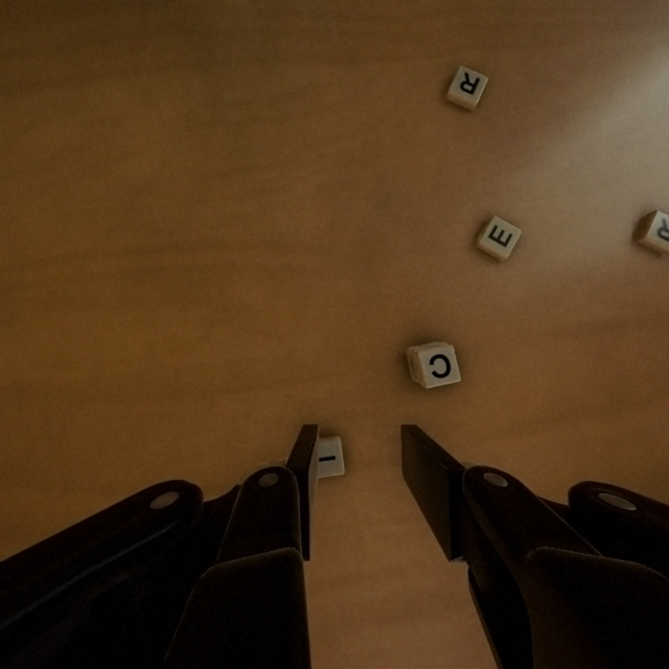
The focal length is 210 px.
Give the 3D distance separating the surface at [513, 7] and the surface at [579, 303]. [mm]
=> 186mm
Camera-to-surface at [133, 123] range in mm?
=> 122mm
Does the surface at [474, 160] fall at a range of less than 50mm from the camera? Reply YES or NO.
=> NO
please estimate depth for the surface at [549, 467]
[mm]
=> 113mm
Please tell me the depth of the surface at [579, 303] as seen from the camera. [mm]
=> 118mm
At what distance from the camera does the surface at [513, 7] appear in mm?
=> 128mm
